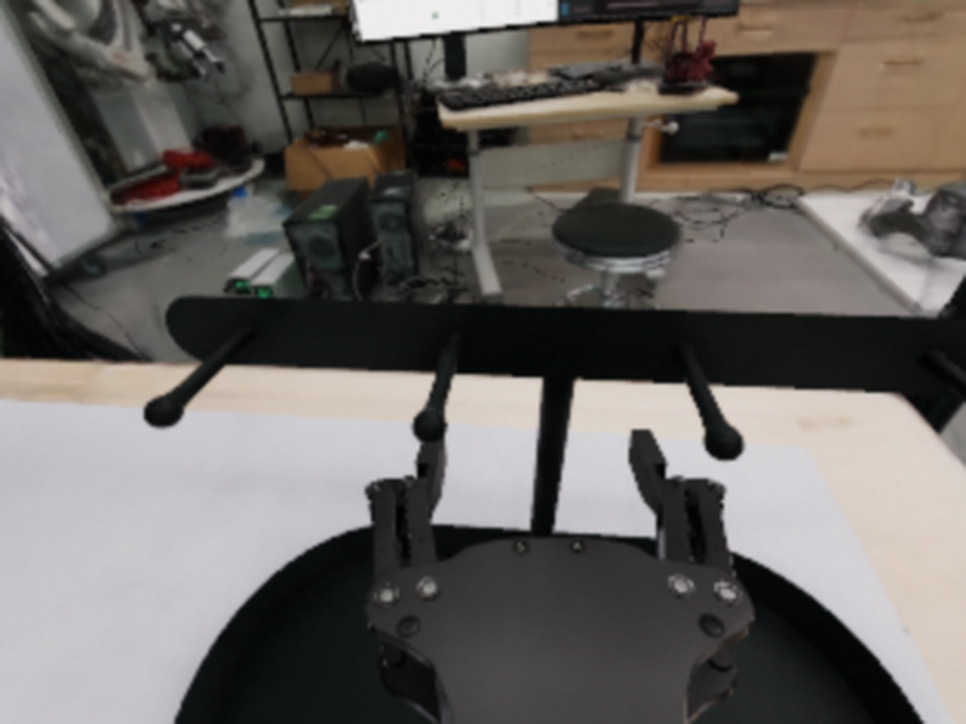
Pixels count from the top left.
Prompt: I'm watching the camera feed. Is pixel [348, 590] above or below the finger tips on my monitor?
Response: Below

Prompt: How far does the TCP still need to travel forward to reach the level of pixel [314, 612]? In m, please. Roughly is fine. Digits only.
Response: 0.02

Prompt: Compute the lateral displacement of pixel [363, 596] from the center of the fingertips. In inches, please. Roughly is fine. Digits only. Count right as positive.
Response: -3

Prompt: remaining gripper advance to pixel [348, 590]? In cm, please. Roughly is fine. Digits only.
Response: 3

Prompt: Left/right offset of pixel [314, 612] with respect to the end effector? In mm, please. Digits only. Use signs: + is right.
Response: -113

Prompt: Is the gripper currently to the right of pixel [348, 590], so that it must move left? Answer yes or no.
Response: Yes

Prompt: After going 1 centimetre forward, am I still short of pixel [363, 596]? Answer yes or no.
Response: Yes

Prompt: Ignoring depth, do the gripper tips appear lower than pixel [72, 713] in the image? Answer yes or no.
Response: No

